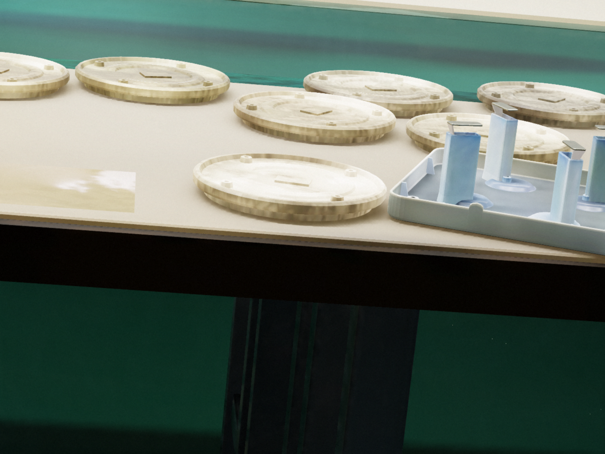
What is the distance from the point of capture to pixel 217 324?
10.049ft

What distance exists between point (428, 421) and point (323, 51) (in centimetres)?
127.2

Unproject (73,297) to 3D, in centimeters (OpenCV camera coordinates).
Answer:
(-41.3, 12.8, 312.5)

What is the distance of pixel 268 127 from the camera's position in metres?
1.174

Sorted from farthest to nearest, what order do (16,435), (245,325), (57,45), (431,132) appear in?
(16,435) > (245,325) > (57,45) > (431,132)

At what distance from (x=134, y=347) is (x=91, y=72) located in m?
1.665

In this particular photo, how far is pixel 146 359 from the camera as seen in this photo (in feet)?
9.379

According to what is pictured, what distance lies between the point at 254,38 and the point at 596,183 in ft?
1.938

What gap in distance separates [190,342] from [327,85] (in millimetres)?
1685

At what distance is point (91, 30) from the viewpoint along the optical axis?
5.042 ft

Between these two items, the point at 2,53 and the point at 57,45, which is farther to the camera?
the point at 57,45

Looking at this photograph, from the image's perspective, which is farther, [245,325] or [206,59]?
[245,325]

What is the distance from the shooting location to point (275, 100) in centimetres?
123.6

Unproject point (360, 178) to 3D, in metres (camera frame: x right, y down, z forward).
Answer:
(0.035, -0.029, 1.047)

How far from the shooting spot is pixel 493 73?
5.013 feet

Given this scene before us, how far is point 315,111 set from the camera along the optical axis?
3.987 ft

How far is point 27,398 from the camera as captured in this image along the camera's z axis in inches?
104.17
